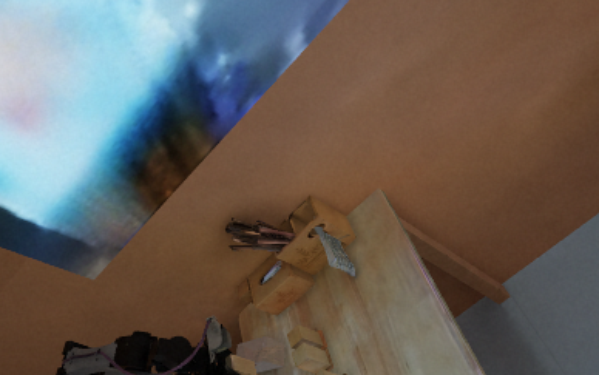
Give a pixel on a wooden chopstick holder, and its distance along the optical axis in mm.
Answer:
(307, 258), 1440 mm

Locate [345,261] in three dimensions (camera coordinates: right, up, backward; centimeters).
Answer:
(11.5, -18.8, -136.2)

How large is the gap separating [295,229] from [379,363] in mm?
392

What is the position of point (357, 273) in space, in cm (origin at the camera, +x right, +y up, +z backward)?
(14.8, -22.2, -137.9)

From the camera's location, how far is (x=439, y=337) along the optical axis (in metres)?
1.134

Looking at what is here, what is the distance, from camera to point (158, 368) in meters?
1.188

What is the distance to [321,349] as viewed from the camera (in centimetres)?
134.2

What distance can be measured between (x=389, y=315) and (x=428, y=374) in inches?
6.75

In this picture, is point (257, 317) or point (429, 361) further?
point (257, 317)

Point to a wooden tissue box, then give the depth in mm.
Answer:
[274,287], 1456 mm

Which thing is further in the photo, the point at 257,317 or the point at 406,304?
the point at 257,317

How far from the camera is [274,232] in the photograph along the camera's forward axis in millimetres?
1320

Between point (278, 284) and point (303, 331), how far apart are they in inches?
6.52

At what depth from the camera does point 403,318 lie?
1218mm

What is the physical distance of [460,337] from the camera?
109.9cm

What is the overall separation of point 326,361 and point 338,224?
345mm

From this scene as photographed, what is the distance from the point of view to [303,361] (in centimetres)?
126.4

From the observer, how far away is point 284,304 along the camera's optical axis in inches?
59.10
